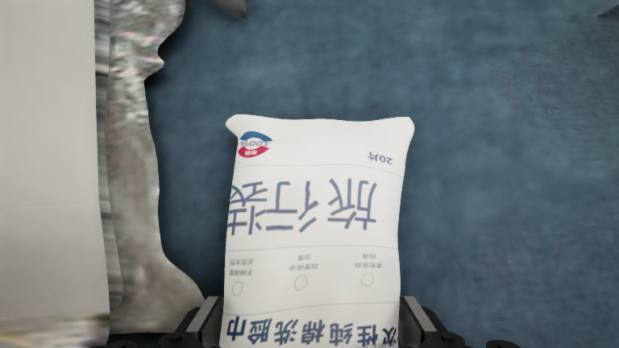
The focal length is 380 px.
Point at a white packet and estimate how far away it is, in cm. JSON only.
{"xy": [345, 242], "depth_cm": 17.8}
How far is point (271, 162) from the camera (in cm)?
19.3
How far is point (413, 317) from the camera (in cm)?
15.8
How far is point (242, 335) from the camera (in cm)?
16.7
